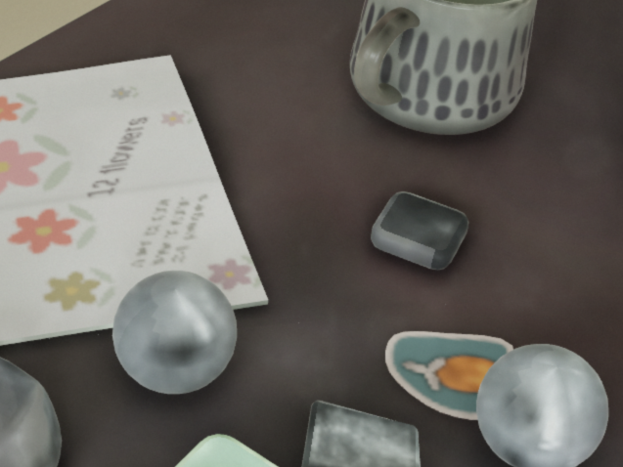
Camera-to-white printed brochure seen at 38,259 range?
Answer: Close to 53.6 cm.
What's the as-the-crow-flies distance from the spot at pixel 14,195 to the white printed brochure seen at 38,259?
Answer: About 5.1 cm.
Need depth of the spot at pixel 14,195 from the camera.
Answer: It's roughly 56.8 cm from the lens.
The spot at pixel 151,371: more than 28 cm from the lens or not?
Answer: Yes.
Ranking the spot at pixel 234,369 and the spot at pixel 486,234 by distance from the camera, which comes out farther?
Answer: I think the spot at pixel 486,234.
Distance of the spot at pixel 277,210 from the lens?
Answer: Close to 58.8 cm.
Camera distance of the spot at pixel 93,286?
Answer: Somewhere near 52.6 cm.
